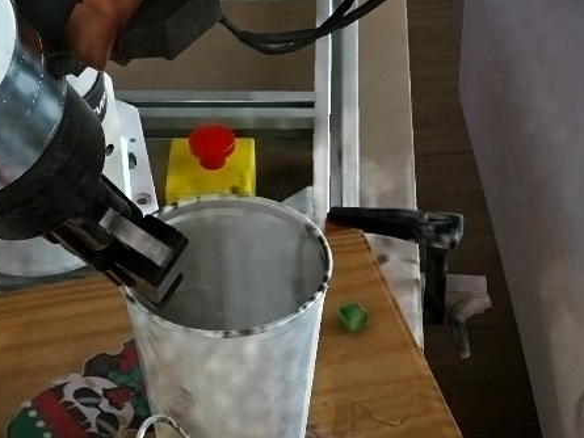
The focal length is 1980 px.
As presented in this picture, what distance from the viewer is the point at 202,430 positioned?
1.063m

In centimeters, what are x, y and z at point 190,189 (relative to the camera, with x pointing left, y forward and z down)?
(8.1, 159.5, -2.4)

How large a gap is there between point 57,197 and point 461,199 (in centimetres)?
194.5

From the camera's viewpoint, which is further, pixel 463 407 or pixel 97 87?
pixel 463 407

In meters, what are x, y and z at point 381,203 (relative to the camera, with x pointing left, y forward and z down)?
(-0.074, 1.658, -0.013)

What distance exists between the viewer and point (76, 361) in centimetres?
118.9

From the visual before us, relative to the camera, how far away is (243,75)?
179.8 cm

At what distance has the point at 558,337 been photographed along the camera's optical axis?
2.107 metres

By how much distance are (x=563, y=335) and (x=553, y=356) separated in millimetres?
42

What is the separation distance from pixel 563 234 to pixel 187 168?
686 mm

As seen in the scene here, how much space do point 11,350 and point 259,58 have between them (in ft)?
2.221

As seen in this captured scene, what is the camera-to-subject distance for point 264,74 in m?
1.799

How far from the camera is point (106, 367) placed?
3.884 ft

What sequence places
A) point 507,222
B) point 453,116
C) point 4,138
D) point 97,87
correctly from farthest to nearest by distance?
point 453,116
point 507,222
point 97,87
point 4,138

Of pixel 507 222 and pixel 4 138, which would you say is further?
pixel 507 222

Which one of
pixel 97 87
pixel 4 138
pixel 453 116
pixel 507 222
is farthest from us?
pixel 453 116

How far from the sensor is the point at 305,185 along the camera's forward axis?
1.677 meters

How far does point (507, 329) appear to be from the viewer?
2565mm

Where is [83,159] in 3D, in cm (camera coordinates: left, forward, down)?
(9.0, 85.4, -2.6)

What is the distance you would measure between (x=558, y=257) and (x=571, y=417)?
0.202 metres

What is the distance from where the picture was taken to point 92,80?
4.787 ft

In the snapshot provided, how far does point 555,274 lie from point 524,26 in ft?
1.430

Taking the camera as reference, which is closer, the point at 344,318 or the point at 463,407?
the point at 344,318
